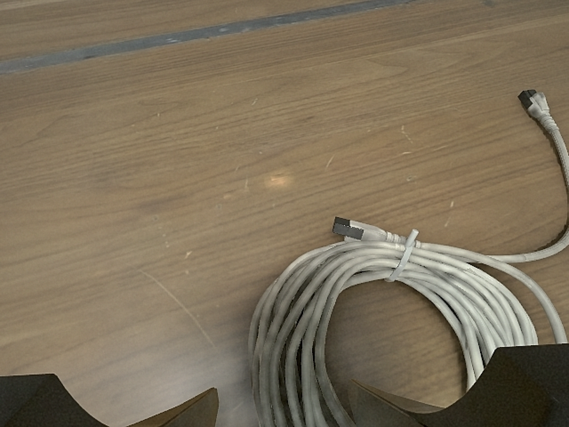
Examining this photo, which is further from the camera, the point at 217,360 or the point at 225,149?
the point at 225,149

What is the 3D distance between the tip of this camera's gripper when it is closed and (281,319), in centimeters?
3.4

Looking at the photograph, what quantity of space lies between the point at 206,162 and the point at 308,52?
0.512ft

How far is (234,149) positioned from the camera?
8.75 inches

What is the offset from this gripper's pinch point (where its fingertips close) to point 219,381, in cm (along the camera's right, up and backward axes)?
(-3.7, -0.5, -1.6)

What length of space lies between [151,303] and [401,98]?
26.1cm

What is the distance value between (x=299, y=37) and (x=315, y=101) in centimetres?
8.8

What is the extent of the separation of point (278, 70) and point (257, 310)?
0.708 ft

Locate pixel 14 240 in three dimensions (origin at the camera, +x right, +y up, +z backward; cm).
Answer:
(-18.5, -1.9, -18.7)

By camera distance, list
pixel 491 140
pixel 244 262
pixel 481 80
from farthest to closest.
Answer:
pixel 481 80, pixel 491 140, pixel 244 262

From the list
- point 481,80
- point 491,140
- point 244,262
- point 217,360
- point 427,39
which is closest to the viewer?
point 217,360

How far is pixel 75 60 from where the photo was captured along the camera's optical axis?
25.9cm

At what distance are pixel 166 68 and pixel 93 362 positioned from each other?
0.245 metres

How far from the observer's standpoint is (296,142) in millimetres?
226

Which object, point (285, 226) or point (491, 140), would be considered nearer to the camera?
point (285, 226)

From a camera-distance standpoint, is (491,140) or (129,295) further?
(491,140)

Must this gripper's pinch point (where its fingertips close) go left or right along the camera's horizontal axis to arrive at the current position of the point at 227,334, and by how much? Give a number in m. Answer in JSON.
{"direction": "left", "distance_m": 0.034}

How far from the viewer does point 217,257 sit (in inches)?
7.32

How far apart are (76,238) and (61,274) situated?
0.080 ft

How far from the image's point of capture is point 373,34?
28.5cm

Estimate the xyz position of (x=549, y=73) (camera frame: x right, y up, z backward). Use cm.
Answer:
(25.9, 13.7, -26.7)

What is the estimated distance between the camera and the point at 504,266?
16.2 cm

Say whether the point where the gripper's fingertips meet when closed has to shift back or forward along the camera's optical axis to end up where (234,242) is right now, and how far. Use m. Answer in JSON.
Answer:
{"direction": "forward", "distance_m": 0.049}

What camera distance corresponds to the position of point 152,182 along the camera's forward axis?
0.208m

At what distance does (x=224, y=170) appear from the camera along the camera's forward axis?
8.42 inches

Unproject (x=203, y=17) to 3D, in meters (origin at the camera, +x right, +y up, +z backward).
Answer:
(-0.086, 0.208, -0.290)

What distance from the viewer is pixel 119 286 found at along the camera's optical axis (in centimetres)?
17.7
